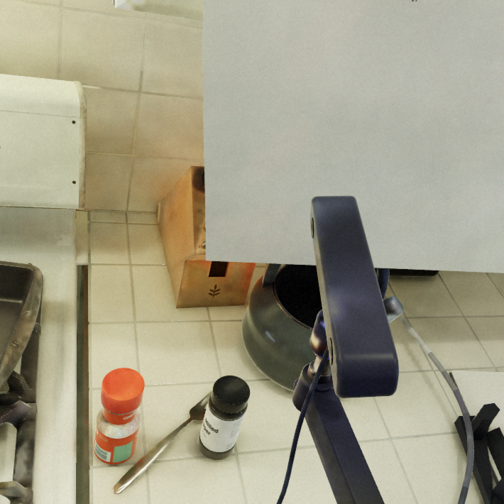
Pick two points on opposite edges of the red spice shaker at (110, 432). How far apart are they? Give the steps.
True size ~ 4.7 cm
Edge pixels: (95, 431), (138, 436)
Apparent size = sqrt((138 - 95)**2 + (436 - 431)**2) = 43 px
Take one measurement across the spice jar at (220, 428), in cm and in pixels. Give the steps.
True size ~ 4.3 cm
Edge pixels: (202, 423), (238, 434)
Apparent size = sqrt((238 - 202)**2 + (434 - 423)**2) = 38 px
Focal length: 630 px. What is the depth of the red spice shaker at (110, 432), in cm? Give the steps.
Depth = focal length * true size / apparent size = 630 * 4.7 / 43 = 68.9 cm
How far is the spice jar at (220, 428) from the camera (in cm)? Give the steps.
Depth = focal length * true size / apparent size = 630 * 4.3 / 38 = 71.3 cm
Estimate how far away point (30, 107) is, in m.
0.79
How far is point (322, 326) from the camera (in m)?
0.42
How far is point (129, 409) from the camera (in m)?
0.65
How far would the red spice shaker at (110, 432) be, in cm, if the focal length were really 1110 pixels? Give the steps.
Depth = focal length * true size / apparent size = 1110 * 4.7 / 43 = 121.3 cm
